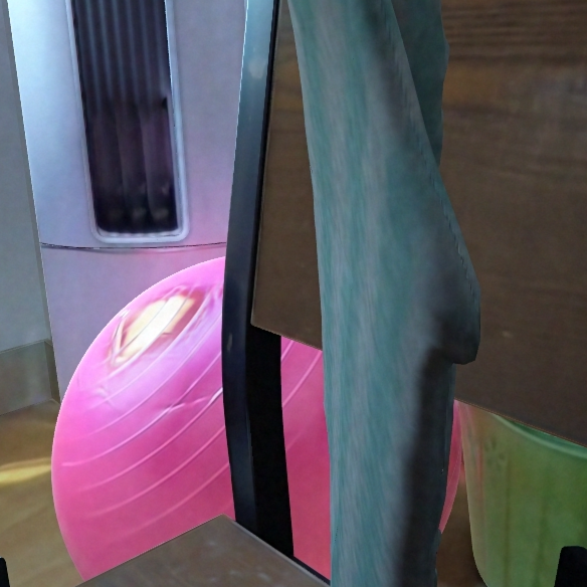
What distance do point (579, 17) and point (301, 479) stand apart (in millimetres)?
540

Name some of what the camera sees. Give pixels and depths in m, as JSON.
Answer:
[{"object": "striped cloth", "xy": [373, 250], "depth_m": 0.084}]

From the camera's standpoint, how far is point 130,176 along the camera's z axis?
111.6cm

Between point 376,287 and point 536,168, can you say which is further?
point 536,168

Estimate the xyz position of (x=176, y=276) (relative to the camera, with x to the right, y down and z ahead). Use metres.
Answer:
(-0.136, -0.019, 0.914)

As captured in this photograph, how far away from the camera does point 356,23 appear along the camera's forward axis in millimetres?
80

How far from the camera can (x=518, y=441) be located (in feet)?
2.880

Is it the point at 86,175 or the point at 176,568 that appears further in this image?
the point at 86,175

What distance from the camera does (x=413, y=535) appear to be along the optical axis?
83mm

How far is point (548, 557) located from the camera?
91.8 centimetres

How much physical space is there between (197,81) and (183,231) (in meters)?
0.213

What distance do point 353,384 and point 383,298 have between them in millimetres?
24

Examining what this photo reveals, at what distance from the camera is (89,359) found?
34.62 inches

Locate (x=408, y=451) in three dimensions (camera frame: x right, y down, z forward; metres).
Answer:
(0.011, 0.015, 0.078)

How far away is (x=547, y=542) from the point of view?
0.909 meters

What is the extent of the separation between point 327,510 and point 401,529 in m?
0.688

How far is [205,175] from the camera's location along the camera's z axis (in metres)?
1.124

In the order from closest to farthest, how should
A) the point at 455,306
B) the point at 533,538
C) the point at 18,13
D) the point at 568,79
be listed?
the point at 455,306 → the point at 568,79 → the point at 533,538 → the point at 18,13
